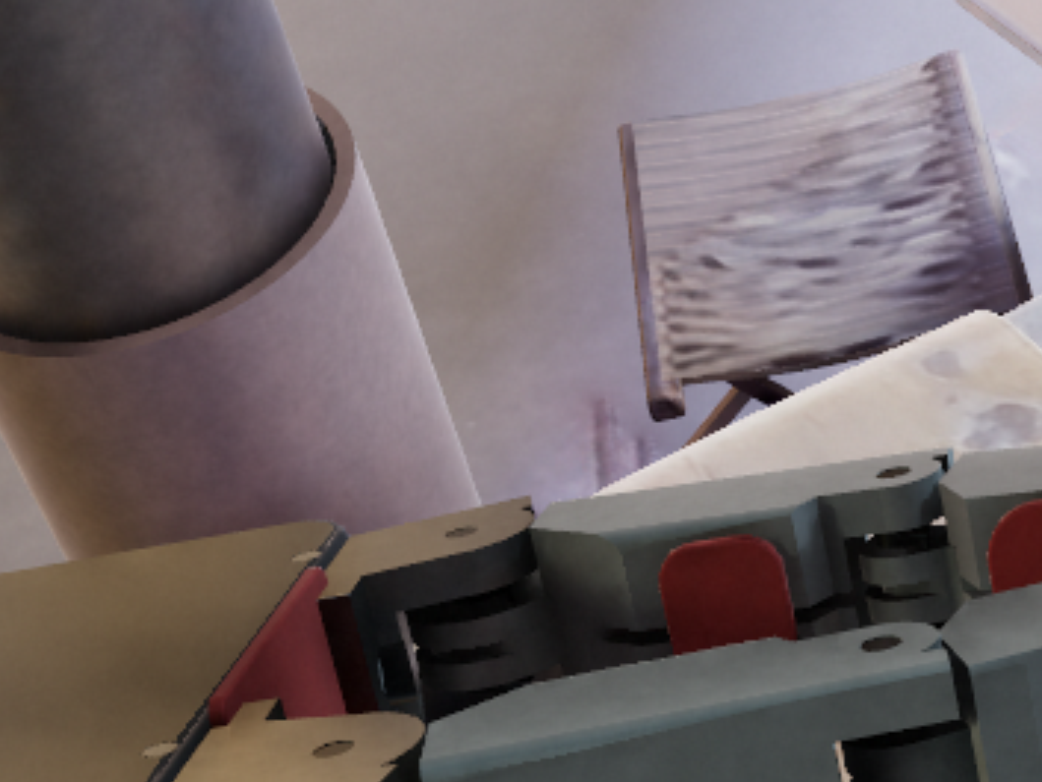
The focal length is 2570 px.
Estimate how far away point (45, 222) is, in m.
0.814
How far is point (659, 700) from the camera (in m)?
0.348
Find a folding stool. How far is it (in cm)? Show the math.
Pixel: (763, 240)
Opposite edges: (634, 292), (1003, 186)
Apparent span = sqrt((1003 - 634)**2 + (292 - 186)**2) = 384 px
Physical span ~ 25.8 cm
Distance from the camera = focal length * physical span / apparent span = 2570 * 25.8 / 384 = 172.7 cm
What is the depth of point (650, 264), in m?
1.747
